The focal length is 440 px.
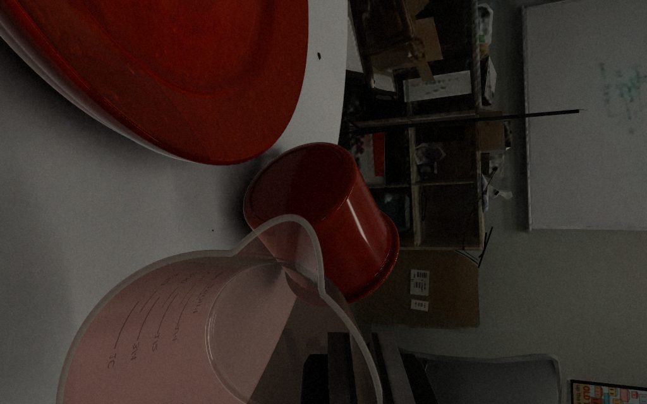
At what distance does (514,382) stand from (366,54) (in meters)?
1.46

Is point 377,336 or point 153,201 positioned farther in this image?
point 153,201

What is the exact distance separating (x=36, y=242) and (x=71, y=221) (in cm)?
1.6

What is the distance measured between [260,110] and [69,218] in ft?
0.41

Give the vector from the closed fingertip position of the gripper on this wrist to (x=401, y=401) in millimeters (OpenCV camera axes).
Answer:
(7, -4, -37)

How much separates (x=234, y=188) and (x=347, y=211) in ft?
0.26

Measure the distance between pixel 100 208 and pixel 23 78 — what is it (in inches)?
2.26

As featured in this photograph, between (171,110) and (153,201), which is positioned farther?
(153,201)

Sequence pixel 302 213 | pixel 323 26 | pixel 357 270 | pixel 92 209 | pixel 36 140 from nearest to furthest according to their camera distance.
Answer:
pixel 36 140 → pixel 92 209 → pixel 302 213 → pixel 357 270 → pixel 323 26

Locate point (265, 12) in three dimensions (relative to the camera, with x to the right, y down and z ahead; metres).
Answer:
(-0.039, -0.127, 0.293)

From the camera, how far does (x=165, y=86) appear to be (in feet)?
0.63

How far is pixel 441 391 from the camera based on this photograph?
1.87 m

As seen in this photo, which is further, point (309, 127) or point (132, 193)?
point (309, 127)

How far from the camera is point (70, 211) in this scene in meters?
0.17

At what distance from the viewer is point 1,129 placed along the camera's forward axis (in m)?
0.15

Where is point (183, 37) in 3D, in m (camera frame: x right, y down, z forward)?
(-0.070, -0.082, 0.218)

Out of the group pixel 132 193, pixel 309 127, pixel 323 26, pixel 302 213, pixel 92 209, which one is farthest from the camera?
pixel 323 26

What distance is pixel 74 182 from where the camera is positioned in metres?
0.18

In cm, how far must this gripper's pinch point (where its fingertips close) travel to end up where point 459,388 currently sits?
193.0

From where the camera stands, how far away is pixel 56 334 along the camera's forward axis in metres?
0.17

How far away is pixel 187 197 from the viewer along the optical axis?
24.1cm

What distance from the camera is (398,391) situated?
0.10m

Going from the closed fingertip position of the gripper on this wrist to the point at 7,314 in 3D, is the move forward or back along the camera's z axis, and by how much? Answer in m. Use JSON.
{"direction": "forward", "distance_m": 0.019}

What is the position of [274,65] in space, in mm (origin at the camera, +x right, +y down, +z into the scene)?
(-32, -90, 287)

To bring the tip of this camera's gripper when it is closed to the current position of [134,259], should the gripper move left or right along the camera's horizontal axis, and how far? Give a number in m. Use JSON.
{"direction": "left", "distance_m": 0.099}

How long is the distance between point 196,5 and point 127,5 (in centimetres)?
4.9

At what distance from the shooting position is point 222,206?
0.27 metres
